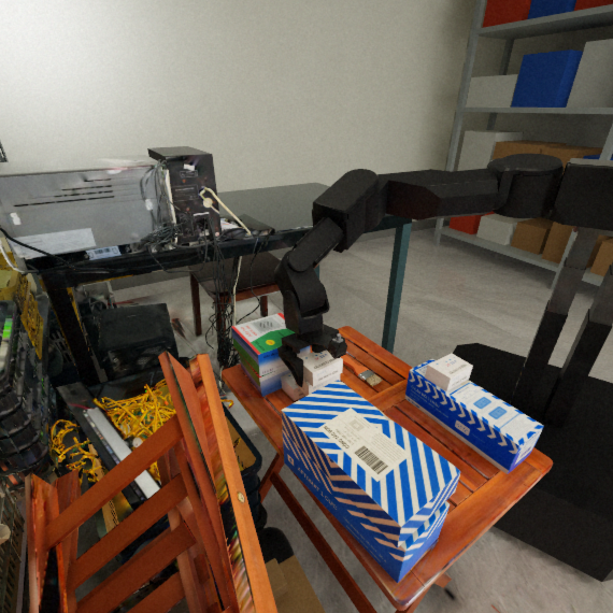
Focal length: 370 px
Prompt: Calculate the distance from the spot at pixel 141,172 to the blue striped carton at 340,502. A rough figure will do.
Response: 83 centimeters

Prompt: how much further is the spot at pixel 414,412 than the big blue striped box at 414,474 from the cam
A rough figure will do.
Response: 29 centimeters

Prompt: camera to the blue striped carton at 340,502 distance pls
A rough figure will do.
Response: 53 centimeters

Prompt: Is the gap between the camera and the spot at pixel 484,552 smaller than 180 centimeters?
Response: yep

